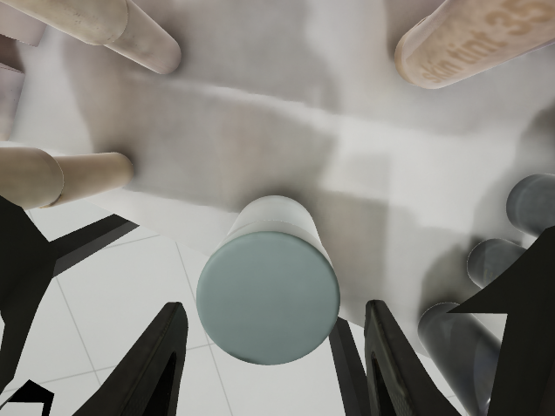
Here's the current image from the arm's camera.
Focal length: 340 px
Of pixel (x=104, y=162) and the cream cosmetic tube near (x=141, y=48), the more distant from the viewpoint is pixel (x=104, y=162).
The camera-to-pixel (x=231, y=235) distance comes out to 4.0 in.
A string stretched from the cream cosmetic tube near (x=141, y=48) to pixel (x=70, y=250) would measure 24.8 in.
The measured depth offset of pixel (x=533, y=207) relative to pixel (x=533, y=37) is 2.4 in.
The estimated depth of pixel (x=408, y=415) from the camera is 3.0 in.
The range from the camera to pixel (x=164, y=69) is 5.7 in.
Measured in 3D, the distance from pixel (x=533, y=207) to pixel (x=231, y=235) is 5.1 in.
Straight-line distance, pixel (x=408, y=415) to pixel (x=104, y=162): 5.2 in.
